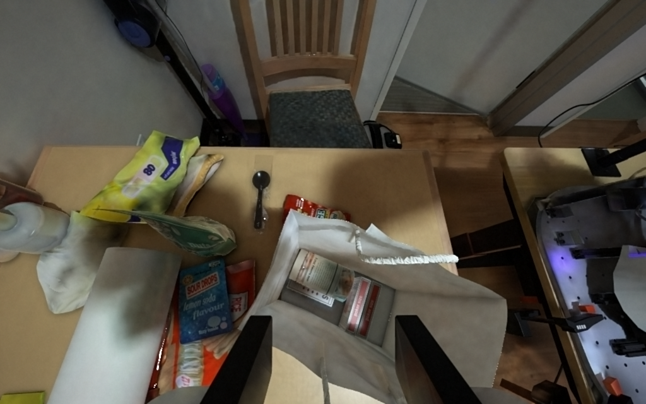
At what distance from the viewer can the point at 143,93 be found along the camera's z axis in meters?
0.844

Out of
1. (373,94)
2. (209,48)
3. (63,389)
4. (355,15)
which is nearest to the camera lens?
(63,389)

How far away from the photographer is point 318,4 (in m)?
0.867

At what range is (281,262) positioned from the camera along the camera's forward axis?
0.861 feet

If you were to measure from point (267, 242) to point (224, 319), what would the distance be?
15.2cm

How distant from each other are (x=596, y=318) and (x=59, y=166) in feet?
3.578

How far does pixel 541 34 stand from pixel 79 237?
6.427ft

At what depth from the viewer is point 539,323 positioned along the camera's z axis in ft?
3.957

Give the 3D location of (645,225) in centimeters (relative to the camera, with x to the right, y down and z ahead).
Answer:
(73.9, 5.4, 52.4)

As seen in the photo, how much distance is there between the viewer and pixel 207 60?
104.1 cm

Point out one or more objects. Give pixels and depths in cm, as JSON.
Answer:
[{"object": "vacuum cleaner", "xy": [140, 23], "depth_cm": 71.7}, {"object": "blue snack packet", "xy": [202, 282], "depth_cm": 41.1}, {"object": "black plastic spoon", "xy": [258, 181], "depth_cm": 50.3}, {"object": "green pouch", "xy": [202, 242], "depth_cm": 33.4}, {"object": "wooden chair", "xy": [334, 128], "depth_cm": 94.0}, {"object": "white paper towel roll", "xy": [105, 274], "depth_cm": 33.0}]

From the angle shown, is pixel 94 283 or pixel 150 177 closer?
pixel 94 283

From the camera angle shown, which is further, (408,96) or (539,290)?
(408,96)

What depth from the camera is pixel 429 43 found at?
142.0 cm

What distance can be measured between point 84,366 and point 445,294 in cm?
46.5

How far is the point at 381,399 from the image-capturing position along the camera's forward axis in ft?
0.579

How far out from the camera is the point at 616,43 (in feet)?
3.293

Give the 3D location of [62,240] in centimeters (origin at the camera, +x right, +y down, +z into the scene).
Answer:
(-48.0, 7.0, 42.1)
